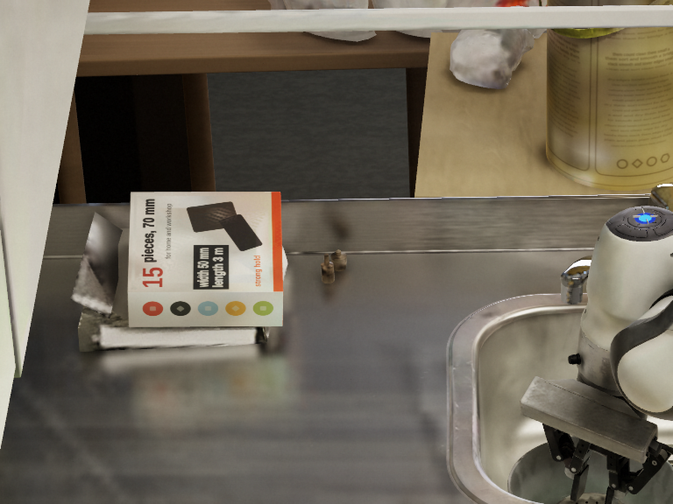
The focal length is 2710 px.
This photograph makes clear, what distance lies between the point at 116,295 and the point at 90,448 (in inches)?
9.15

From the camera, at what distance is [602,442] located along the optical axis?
8.466 feet

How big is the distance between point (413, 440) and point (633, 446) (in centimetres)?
24.6

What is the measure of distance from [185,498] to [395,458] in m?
0.213

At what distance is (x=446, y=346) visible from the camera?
2.835m

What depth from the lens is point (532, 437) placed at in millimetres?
2930

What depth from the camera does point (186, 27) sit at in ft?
9.381

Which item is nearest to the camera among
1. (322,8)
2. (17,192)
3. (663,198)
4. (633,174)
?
(17,192)

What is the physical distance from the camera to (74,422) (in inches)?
108.30

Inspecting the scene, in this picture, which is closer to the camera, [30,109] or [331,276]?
[30,109]

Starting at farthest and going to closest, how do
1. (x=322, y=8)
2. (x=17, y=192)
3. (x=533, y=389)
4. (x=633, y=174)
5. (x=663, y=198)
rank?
(x=322, y=8), (x=633, y=174), (x=663, y=198), (x=533, y=389), (x=17, y=192)

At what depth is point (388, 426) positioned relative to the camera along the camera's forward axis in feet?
8.924

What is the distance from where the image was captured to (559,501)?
279.3 cm

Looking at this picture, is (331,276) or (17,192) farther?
(331,276)

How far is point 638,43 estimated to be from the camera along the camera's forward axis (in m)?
2.967

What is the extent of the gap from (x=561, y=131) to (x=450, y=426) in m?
0.499

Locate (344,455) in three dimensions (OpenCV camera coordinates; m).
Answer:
(0.008, 0.202, 2.682)

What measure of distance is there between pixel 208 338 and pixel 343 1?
2.563ft

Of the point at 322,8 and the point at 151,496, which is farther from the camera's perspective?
the point at 322,8

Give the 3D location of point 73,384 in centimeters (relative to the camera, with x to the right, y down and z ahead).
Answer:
(-27.3, 13.8, 280.8)

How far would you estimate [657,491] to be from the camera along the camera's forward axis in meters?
2.800

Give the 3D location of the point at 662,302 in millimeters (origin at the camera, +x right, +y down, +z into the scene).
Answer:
(303, 47, 2515)

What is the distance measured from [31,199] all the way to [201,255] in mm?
765
